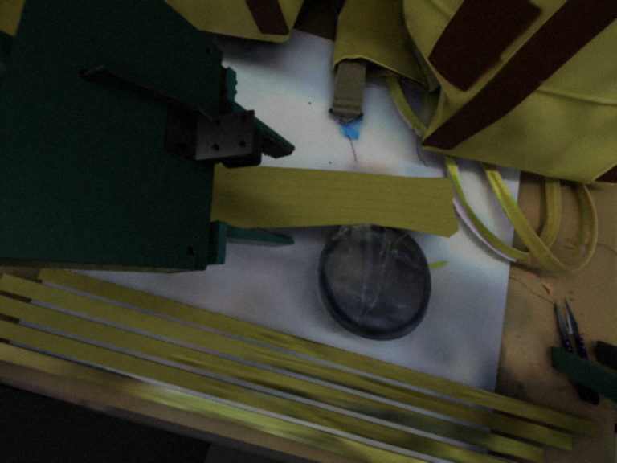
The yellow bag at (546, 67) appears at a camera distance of 18.8 cm.
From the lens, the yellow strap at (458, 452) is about 26.5 cm away.
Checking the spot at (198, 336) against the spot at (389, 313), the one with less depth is the spot at (389, 313).
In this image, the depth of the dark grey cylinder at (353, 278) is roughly 23.0 cm.
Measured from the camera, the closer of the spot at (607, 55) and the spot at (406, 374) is the spot at (607, 55).
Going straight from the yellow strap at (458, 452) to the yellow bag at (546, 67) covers 34.4 cm.
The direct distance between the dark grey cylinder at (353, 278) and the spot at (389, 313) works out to 4.2 cm.
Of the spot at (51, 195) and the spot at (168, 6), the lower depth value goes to the spot at (51, 195).
